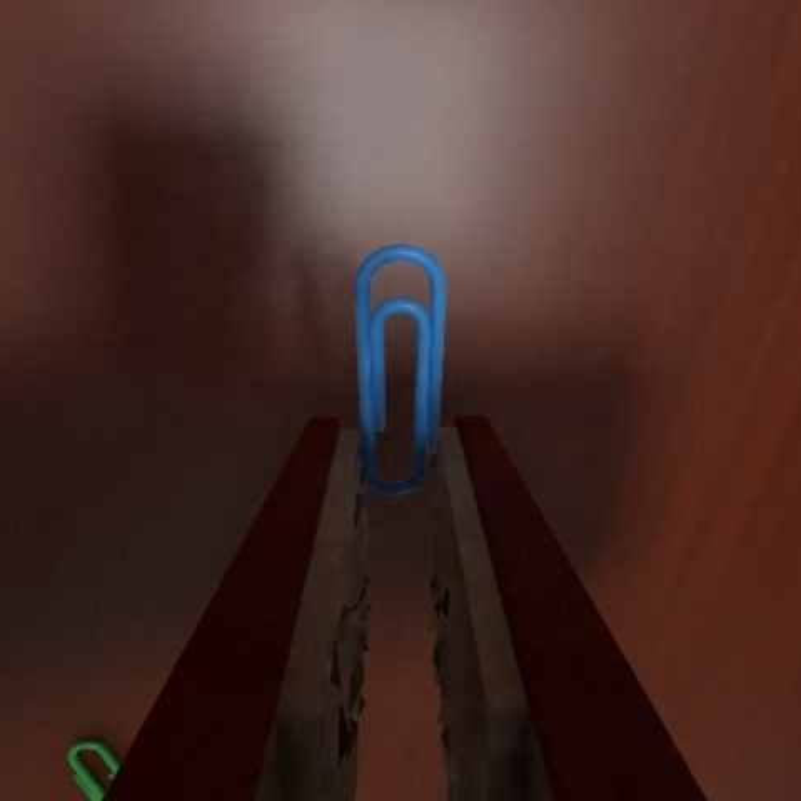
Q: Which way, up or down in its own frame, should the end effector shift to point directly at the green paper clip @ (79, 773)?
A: down
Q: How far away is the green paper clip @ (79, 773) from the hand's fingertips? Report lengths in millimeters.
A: 90
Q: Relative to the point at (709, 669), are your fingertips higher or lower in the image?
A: higher
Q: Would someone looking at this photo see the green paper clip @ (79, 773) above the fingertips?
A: no
